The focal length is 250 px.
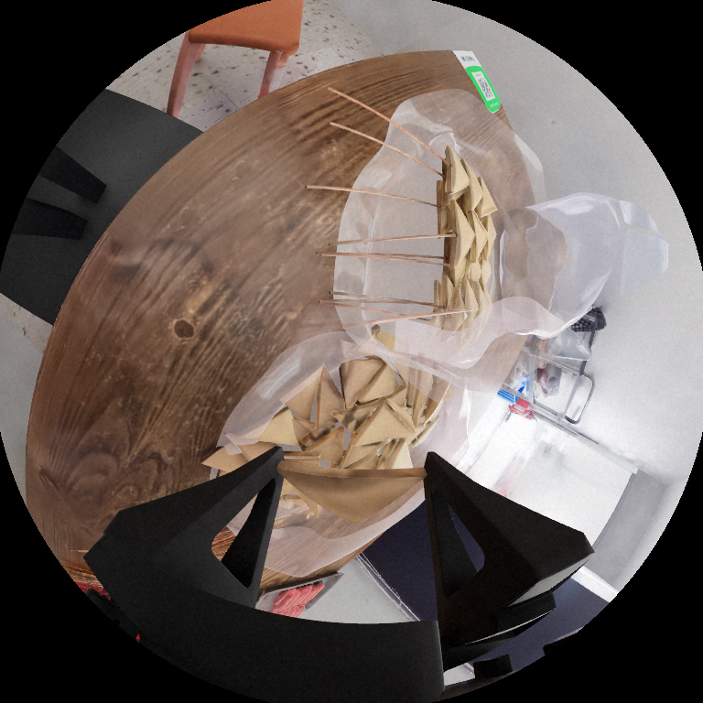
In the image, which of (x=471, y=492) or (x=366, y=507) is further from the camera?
(x=366, y=507)

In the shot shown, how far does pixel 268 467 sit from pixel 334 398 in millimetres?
126

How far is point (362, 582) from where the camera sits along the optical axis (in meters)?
0.790

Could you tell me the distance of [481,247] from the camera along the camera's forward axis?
9.32 inches

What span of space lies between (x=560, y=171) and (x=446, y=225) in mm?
1238

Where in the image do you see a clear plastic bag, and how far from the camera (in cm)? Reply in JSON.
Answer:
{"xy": [292, 379], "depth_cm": 18.3}

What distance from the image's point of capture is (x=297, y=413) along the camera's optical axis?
208 millimetres

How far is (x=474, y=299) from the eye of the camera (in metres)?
0.234

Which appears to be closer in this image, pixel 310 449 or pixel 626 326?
pixel 310 449

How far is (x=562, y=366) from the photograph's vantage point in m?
1.136

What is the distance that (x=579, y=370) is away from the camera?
1.047m

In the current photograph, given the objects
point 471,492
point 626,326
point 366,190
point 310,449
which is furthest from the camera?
point 626,326

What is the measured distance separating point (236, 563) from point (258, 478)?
39 millimetres

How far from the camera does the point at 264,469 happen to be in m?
0.079

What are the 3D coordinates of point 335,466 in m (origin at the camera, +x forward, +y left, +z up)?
(0.241, 0.017, -0.120)

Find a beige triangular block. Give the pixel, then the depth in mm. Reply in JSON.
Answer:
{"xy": [368, 490], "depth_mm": 89}

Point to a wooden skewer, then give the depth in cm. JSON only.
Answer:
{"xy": [470, 297], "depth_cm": 23.1}

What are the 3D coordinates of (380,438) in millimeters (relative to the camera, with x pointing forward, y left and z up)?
(206, -25, -76)

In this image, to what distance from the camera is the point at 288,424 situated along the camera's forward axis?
0.202 m

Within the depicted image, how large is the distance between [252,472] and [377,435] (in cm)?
15.0
